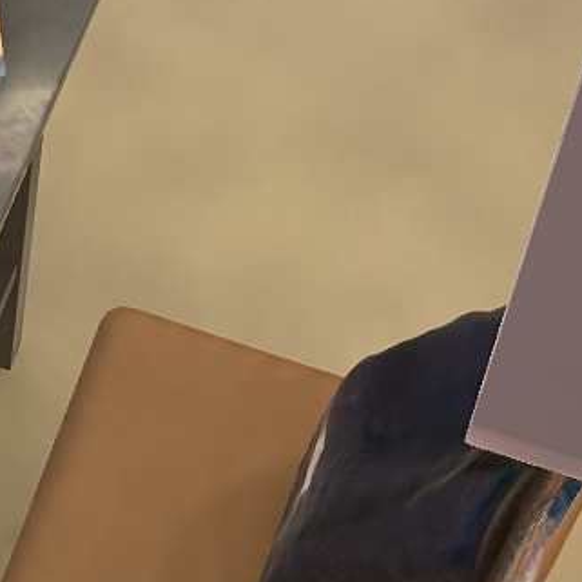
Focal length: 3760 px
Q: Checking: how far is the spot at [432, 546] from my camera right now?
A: Roughly 3.33m from the viewpoint.
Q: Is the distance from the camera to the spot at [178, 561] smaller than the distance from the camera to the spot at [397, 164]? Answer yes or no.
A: yes
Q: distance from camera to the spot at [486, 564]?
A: The spot at [486, 564] sits about 3.37m away.
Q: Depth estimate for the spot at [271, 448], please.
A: The depth is 3.76m.
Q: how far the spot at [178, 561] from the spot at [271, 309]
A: Roughly 0.72m.
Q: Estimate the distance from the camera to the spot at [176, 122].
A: The depth is 4.47m.
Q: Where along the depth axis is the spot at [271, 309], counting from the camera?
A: About 4.36m.
